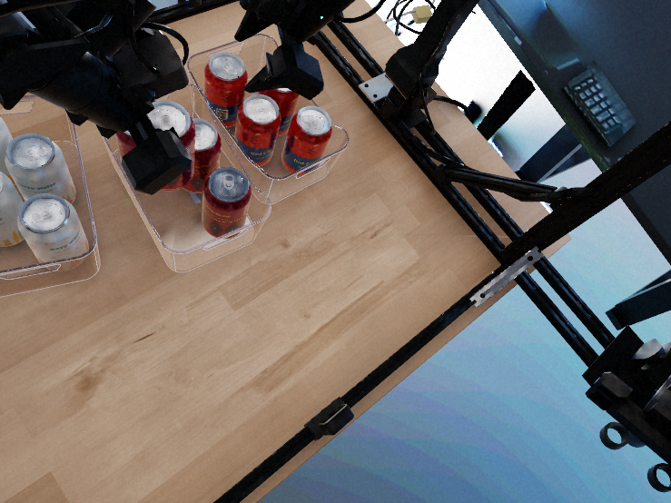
Please identify which of the keyboard near <597, 114> and the white soda can near <31, 169> is nearest the camera. Reply in plain English. Between the keyboard near <597, 114> and the white soda can near <31, 169>, the lens is nearest to the white soda can.
Please identify which of pixel <535, 173> and the dark red soda can near <222, 202> is nearest the camera. Reply in plain English. Between pixel <535, 173> and the dark red soda can near <222, 202>, the lens is nearest to the dark red soda can near <222, 202>.
Please identify which of pixel <135, 93> and pixel <326, 330> is nearest the camera. Reply in plain English. Between pixel <135, 93> and pixel <326, 330>, the lens is nearest to pixel <135, 93>.
Say the depth of pixel <302, 386>. Reply in plain English. Relative to the camera, pixel <302, 386> sits at a depth of 30.5 inches.
Pixel <90, 192> — depth? Reply in plain English. The photo places pixel <90, 192> at a depth of 32.0 inches.
